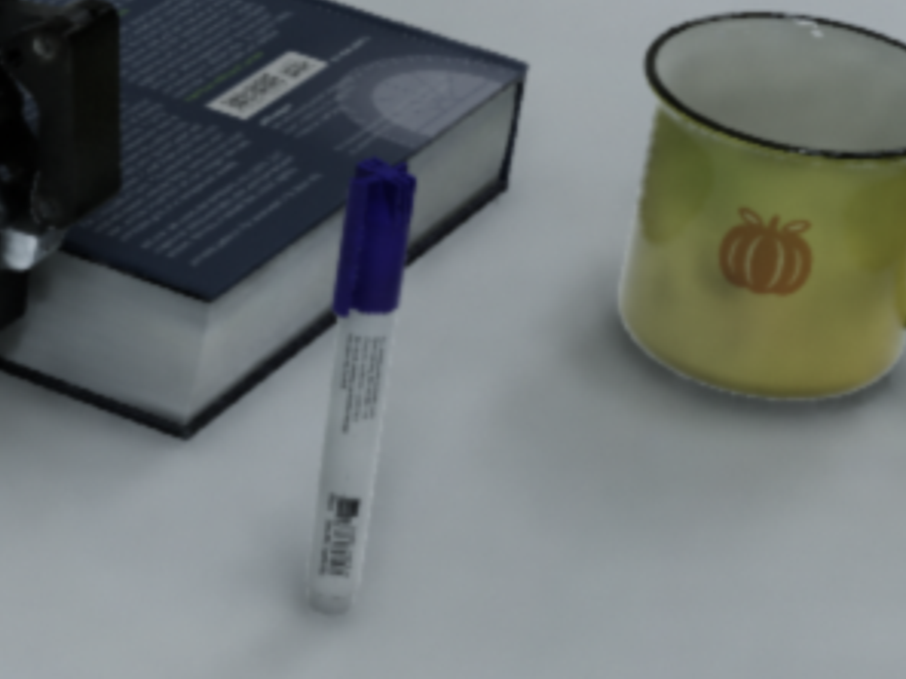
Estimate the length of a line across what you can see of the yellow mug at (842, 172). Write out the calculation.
True span: about 11.8 cm
Edges: (818, 397), (859, 28)
Apparent span = sqrt((859 - 818)^2 + (397 - 28)^2) = 371 px
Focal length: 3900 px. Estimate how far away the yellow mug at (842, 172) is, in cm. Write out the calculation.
Distance from the camera = focal length * true span / apparent span = 3900 * 11.8 / 371 = 124.0 cm
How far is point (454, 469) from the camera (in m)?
1.121
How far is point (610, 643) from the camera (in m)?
1.052
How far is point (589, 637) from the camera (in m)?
1.054
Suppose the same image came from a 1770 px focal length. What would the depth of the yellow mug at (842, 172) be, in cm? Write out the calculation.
Distance from the camera = focal length * true span / apparent span = 1770 * 11.8 / 371 = 56.3 cm
